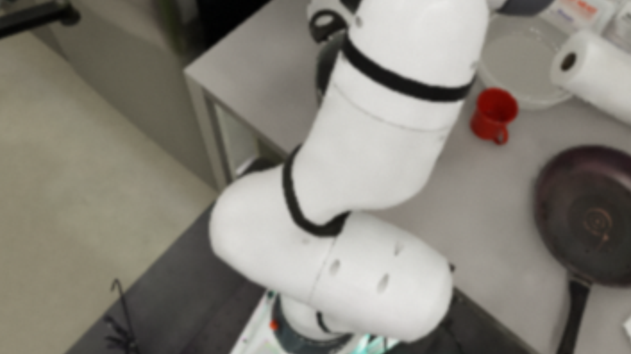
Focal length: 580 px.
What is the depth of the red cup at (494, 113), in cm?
122.7
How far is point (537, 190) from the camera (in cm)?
117.0
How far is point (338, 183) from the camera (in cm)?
48.1
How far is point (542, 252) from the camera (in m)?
1.181
